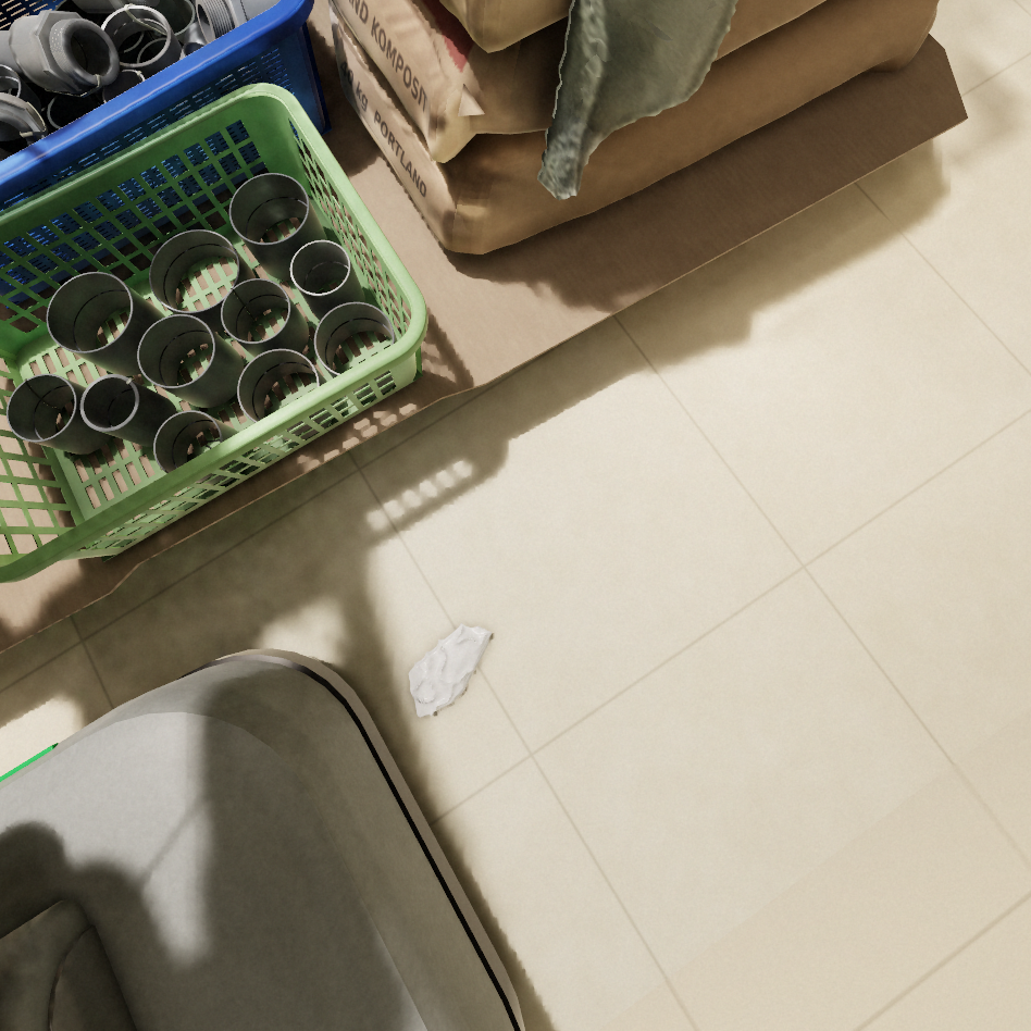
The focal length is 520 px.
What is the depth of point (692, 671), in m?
0.67
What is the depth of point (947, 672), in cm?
66.4
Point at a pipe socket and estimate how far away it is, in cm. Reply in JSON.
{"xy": [295, 333], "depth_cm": 57.6}
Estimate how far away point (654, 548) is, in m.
0.70
